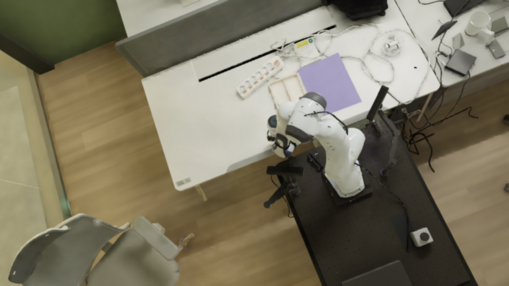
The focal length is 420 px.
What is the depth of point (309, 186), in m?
2.235
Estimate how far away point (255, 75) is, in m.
2.444
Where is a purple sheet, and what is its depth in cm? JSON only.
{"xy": [337, 96], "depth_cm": 237.0}
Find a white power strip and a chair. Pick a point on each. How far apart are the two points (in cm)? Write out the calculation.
White power strip: at (252, 85), depth ≈ 241.8 cm
Chair: at (139, 257), depth ≈ 257.5 cm
Difference in the image plane ≈ 125.8 cm
Depth difference = 257.5 - 241.8 = 15.7 cm
Total distance = sqrt(difference in the image plane^2 + depth difference^2) = sqrt(125.8^2 + 15.7^2) = 126.8 cm
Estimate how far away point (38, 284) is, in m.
2.188
